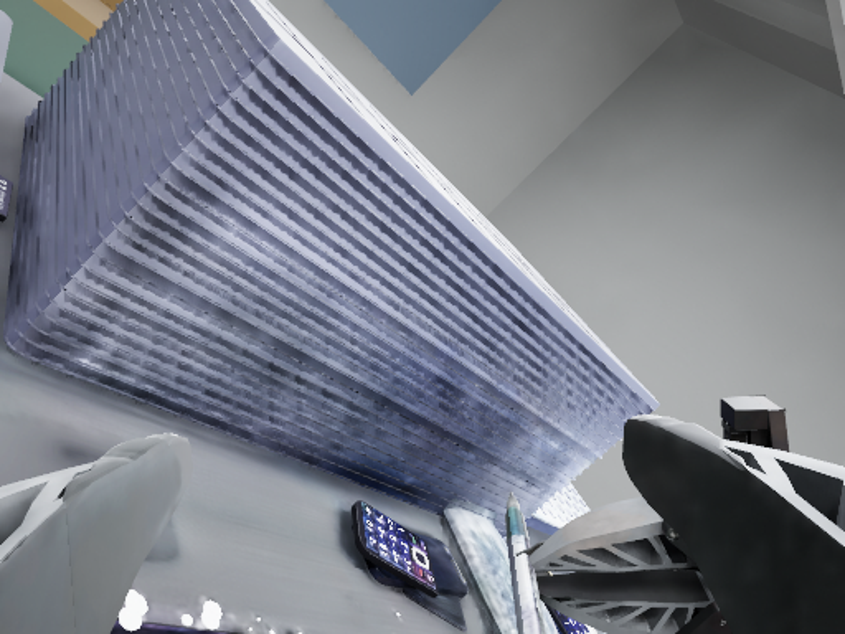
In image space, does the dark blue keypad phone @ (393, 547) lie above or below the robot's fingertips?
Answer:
below
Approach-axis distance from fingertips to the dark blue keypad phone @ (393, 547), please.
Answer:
30.3 cm
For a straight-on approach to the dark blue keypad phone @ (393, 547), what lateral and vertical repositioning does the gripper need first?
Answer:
1.4 cm left; 22.7 cm down
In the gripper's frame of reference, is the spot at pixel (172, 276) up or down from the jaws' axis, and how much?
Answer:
1.6 cm down
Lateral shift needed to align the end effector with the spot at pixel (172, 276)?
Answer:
13.1 cm left
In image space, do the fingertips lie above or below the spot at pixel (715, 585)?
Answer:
above
